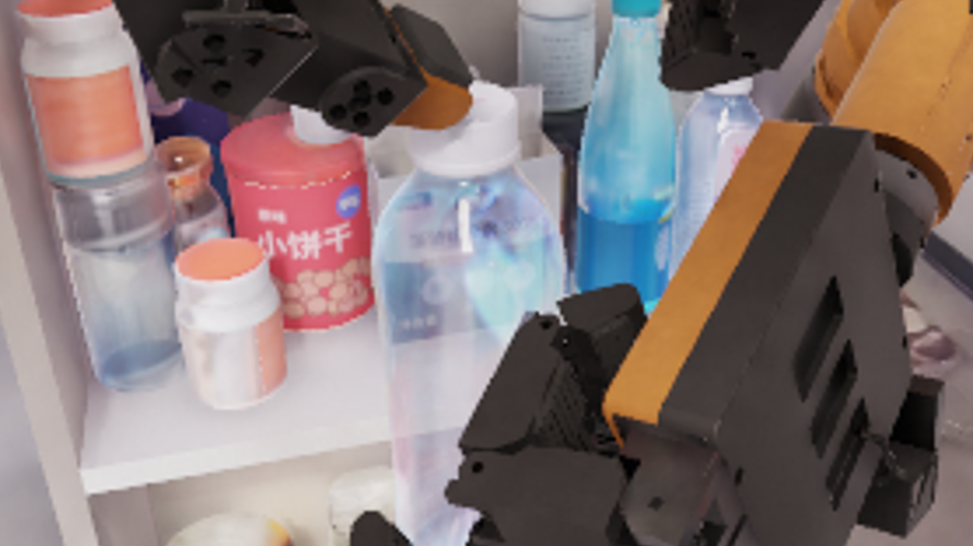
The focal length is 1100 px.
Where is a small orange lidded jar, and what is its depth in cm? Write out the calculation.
Pixel: (225, 362)
Endpoints: (185, 358), (282, 339)
Size in pixels = √((282 - 185)² + (358 - 339)²) = 99 px
Actual size ≈ 5.6 cm
Distance = focal length · actual size / size in pixels = 1100 · 5.6 / 99 = 62.2 cm
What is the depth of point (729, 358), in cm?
28.5
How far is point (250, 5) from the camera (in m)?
0.212
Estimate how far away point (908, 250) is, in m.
0.364
